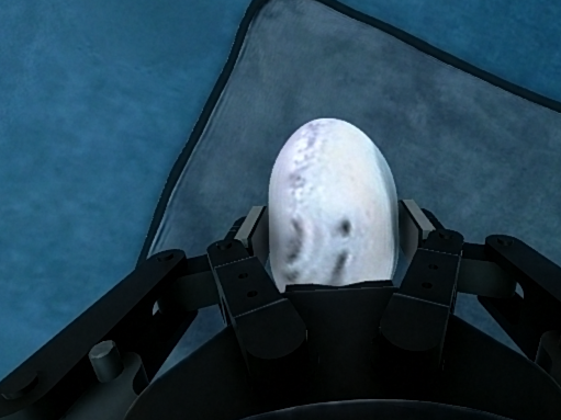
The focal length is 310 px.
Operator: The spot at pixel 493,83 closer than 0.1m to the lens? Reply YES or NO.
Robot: NO.
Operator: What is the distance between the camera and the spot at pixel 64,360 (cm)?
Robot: The depth is 7.6cm.
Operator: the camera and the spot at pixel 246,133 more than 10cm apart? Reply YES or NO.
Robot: YES.
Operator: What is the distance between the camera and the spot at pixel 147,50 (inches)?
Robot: The spot at pixel 147,50 sits about 8.9in away.
